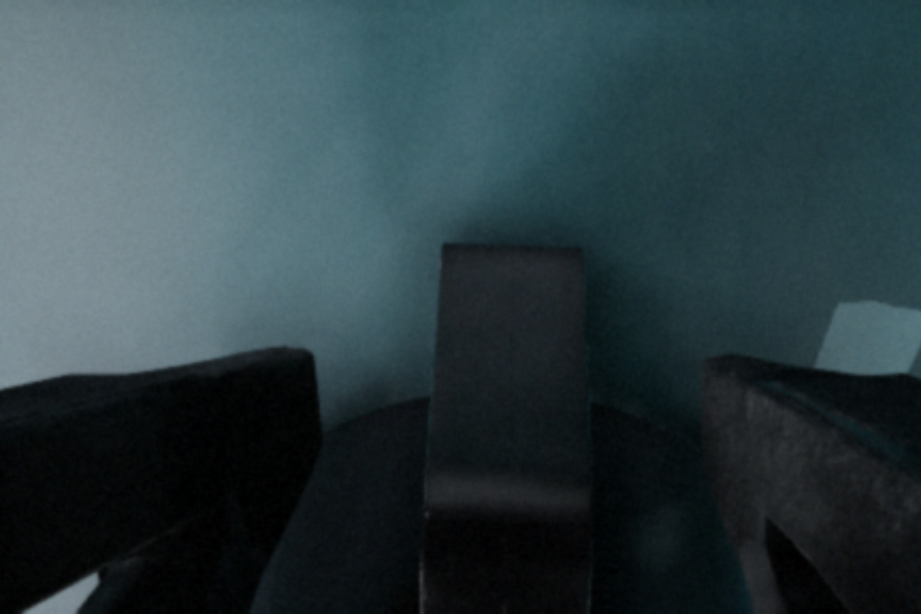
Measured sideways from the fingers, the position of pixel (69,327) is 5.4cm left.
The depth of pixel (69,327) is 14.9cm.
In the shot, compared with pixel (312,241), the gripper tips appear lower.
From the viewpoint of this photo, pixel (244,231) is 14.0cm away.
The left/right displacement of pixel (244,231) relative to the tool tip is 3.0cm left.
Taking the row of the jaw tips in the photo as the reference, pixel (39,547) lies below it.
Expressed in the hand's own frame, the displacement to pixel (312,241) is 2.3cm left, 0.9cm up and 1.8cm forward.
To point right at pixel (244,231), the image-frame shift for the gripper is up.
